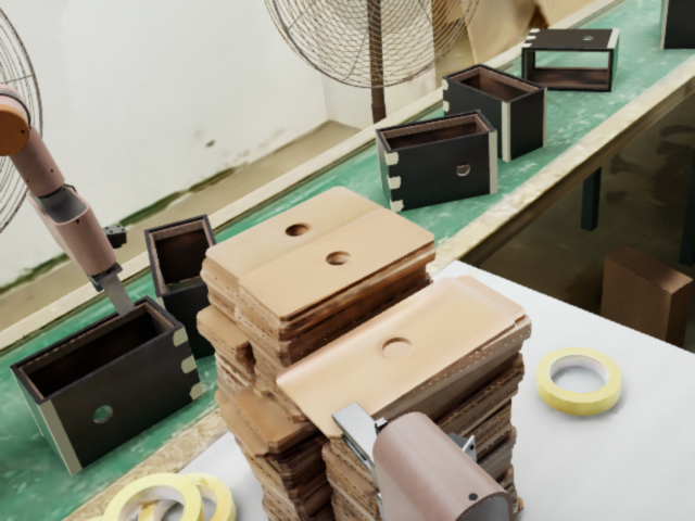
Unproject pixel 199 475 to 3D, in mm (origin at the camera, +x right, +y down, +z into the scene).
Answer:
(-186, 271, 985)

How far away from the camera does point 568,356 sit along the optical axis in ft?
3.56

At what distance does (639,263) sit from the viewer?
2105 mm

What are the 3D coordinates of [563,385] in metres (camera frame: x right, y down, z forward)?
(0.295, 0.172, 1.071)

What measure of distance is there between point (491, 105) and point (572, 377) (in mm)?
708

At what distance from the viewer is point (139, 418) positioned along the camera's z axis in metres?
1.09

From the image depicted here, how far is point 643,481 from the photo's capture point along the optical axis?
0.93 metres

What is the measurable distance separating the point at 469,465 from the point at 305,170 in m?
1.29

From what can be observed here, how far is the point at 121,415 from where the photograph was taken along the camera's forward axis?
3.511ft

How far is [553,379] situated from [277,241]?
18.24 inches

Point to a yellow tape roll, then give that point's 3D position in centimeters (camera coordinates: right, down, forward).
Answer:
(153, 485), at (-23.5, 27.3, 94.9)

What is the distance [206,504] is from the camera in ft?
3.21

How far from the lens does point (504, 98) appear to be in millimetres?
1719

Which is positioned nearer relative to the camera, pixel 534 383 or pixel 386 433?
pixel 386 433

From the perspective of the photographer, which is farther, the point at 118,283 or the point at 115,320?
the point at 115,320

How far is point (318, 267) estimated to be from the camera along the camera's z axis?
0.79 m

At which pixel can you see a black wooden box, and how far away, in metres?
(163, 370), 1.089 metres

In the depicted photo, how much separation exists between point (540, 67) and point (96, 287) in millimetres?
1345

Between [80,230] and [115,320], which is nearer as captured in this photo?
[80,230]

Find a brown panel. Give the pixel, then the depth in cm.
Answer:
(319,389), 62.8 cm
